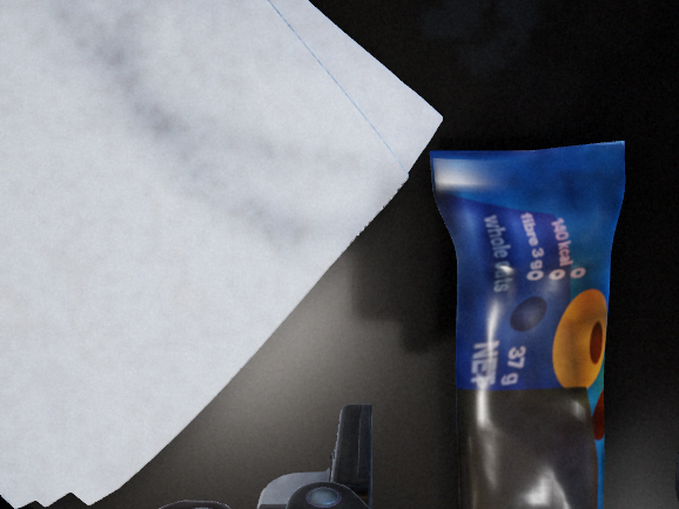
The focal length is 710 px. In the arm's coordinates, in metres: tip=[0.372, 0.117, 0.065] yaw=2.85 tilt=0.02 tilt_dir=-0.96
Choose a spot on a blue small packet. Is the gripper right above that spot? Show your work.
Blue small packet: at (551, 231)
Going straight down, the gripper lands at: (502, 386)
Error right in the picture ≈ 0.011 m
Error up in the picture ≈ 0.043 m
Picture right, in the arm's axes = (cos(yaw), sin(yaw)) = (cos(2.85), sin(2.85)) = (-0.958, 0.287)
Picture up, in the arm's axes = (-sin(yaw), cos(yaw)) = (-0.287, -0.958)
Move = error right × picture right + error up × picture up = 0.011 × (-0.958, 0.287) + 0.043 × (-0.287, -0.958) = (-0.023, -0.038) m
Goal = tip + move = (0.372, 0.117) + (-0.023, -0.038) = (0.349, 0.079) m
Length of the move = √((-0.023)² + (-0.038)²) = 0.044 m
Lined up (within 0.02 m)? 0.044 ≥ 0.02, so no
